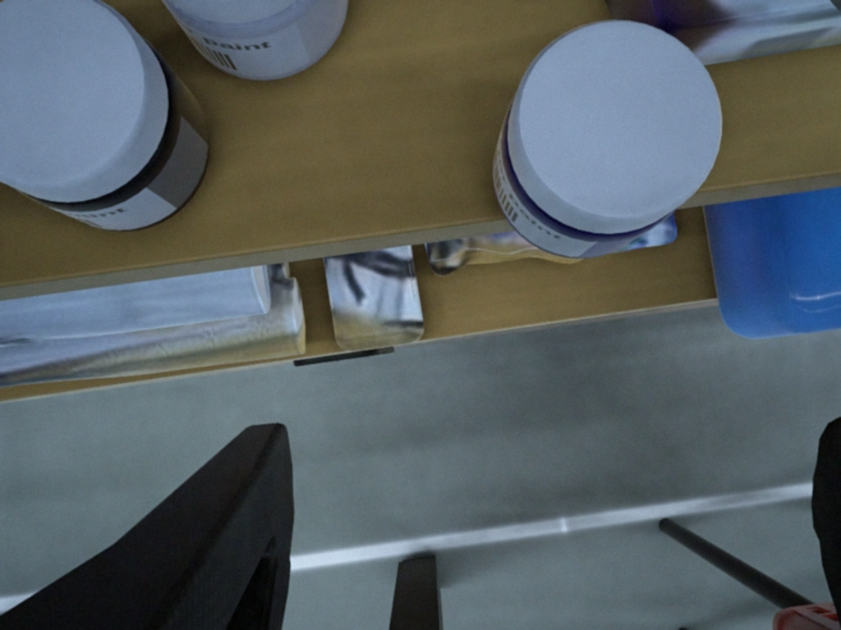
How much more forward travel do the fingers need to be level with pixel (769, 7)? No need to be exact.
13 centimeters more.
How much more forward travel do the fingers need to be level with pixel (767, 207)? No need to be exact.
37 centimeters more.
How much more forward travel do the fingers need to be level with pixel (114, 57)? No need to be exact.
10 centimeters more.
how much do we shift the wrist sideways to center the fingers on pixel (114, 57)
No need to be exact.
Close to 9 centimeters to the left.
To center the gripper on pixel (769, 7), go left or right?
right
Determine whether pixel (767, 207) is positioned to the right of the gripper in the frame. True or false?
True
